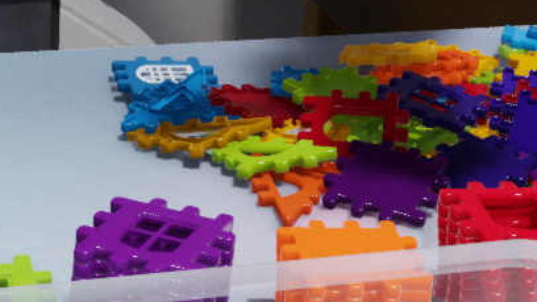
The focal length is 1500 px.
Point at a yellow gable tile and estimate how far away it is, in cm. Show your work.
Location: (162, 137)
Opposite edges: (136, 143), (259, 132)
Size in the image = √((259 - 136)² + (143 - 132)²) = 123 px
Physical size ≈ 6.0 cm
Distance from the camera = focal length · physical size / size in the image = 1500 · 6.0 / 123 = 73.2 cm
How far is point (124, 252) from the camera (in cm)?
54.5
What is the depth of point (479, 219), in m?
0.585
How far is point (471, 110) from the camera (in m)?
0.779
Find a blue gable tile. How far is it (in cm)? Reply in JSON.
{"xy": [148, 112], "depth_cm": 75.7}
